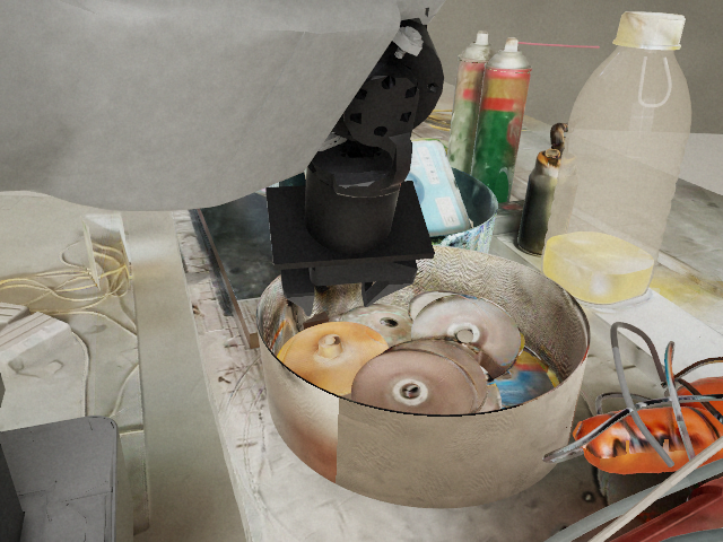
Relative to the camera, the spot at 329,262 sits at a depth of 36.7 cm.
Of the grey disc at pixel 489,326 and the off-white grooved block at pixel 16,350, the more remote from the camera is the off-white grooved block.
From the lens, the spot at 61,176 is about 17.9 cm away.
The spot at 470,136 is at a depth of 92.6 cm.
